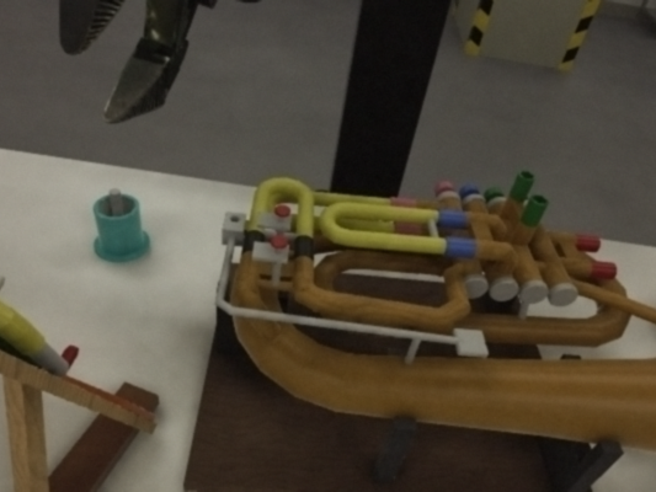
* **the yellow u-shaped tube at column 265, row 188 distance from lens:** 399 millimeters.
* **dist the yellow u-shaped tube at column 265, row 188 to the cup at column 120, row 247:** 208 millimeters.
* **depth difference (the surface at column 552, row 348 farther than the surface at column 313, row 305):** 200 millimeters.
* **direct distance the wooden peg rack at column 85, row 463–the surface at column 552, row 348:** 425 millimeters.
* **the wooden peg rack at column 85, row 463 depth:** 366 millimeters.
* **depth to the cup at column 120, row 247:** 525 millimeters.
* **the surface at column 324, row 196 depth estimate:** 449 millimeters.
